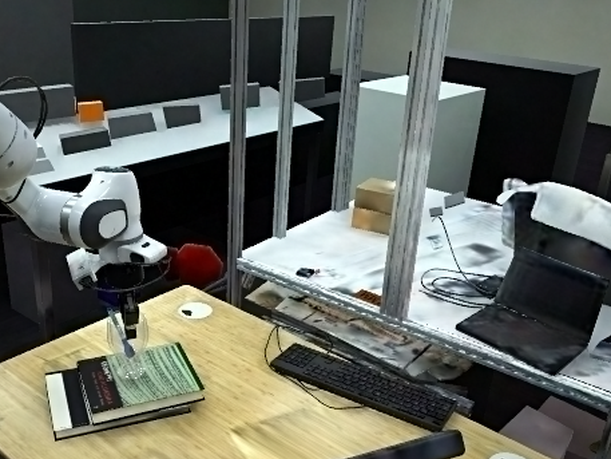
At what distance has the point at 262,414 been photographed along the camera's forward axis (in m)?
1.46

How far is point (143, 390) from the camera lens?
1.41m

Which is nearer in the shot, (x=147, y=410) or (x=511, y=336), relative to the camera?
(x=147, y=410)

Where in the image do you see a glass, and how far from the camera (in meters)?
[129, 357], 1.389 meters

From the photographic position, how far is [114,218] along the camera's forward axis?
3.883ft

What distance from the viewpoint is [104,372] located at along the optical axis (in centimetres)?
145.6

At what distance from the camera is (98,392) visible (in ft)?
4.56

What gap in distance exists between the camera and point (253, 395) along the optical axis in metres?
1.52

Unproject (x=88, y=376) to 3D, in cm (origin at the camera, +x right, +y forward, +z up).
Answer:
(-47.4, 143.8, -32.2)

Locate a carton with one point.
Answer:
(376, 217)

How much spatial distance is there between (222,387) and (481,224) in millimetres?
1507

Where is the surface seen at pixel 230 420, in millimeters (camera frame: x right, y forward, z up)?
(-162, 1426, -414)

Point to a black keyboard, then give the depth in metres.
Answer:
(294, 365), 1.606 metres

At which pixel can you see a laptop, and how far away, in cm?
(547,305), 190.9 cm

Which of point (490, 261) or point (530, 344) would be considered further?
point (490, 261)

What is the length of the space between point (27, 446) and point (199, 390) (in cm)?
36.1

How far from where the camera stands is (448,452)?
76.6 cm

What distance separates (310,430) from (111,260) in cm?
55.4

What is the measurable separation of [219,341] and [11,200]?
73.8 centimetres

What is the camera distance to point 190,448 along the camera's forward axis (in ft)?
4.38

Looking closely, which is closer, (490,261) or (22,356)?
(22,356)
